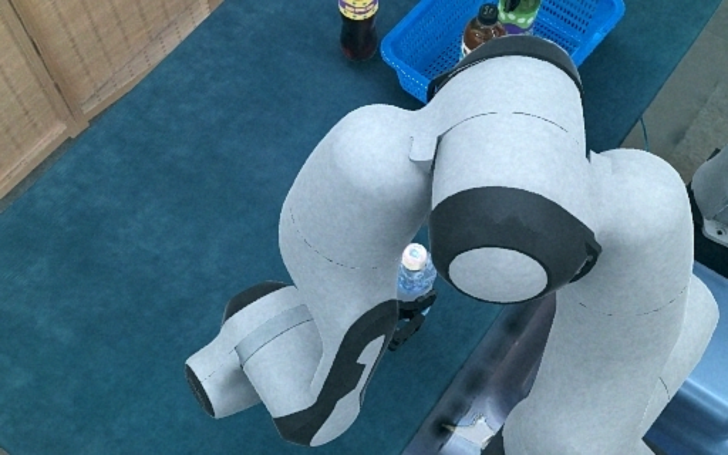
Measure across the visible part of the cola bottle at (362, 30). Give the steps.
Actual size ≈ 5.8 cm
Opposite edges: (341, 30), (376, 30)
Size in pixels = 376 − 341 = 35 px
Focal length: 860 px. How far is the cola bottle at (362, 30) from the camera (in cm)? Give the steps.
Distance from the camera = focal length × actual size ÷ size in pixels = 860 × 5.8 ÷ 35 = 142.5 cm
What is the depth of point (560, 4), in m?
1.47
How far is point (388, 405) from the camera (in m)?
1.20
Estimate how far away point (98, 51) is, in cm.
219.7
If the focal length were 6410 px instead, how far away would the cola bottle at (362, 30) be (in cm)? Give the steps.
Distance from the camera = focal length × actual size ÷ size in pixels = 6410 × 5.8 ÷ 35 = 1062.2 cm
